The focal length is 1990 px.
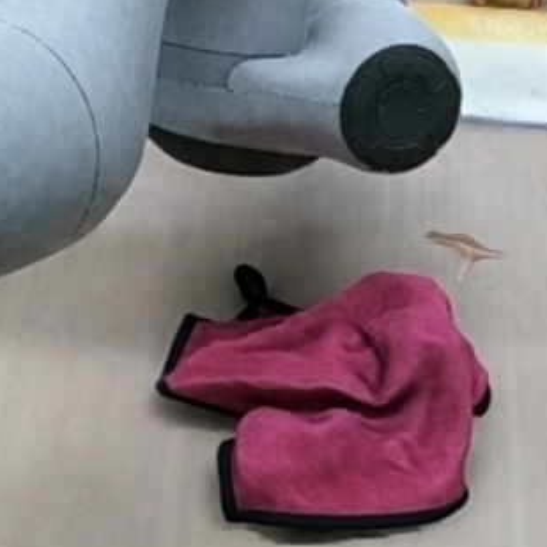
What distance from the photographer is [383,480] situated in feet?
3.453

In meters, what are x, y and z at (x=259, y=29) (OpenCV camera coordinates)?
(-0.007, -0.128, 1.052)

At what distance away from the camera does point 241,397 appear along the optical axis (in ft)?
3.585

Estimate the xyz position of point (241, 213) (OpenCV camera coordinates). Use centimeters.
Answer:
(-2.0, -3.8, 126.7)

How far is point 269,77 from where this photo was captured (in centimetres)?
105.0

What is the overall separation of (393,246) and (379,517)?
9.88 inches

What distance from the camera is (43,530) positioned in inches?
41.02

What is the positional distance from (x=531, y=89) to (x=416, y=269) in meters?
0.213

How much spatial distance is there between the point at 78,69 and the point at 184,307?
359mm

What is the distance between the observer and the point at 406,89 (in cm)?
104.3

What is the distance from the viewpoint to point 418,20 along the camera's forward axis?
108.2cm

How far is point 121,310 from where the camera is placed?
118.9 cm

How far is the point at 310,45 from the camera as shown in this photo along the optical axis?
3.564 ft
